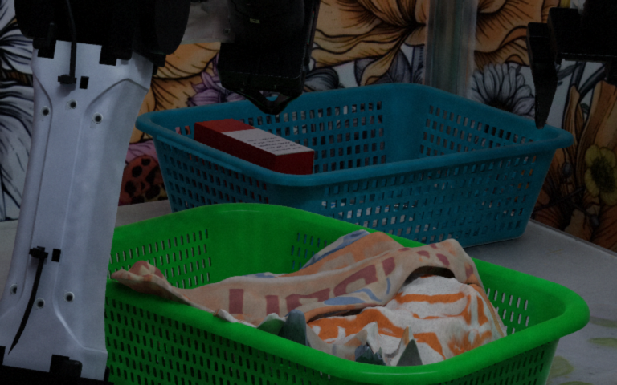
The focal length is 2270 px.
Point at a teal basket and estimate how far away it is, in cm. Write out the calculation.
Position in the image: (401, 98)
Edges: (136, 127), (544, 179)
Span in the image = √((544 − 136)² + (179 − 127)²) = 411 px
Real span ≈ 38.4 cm
Distance = focal length × real span ÷ span in the image = 2270 × 38.4 ÷ 411 = 212.1 cm
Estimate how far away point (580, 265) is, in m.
2.10
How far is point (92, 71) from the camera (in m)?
1.33
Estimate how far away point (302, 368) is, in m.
1.56
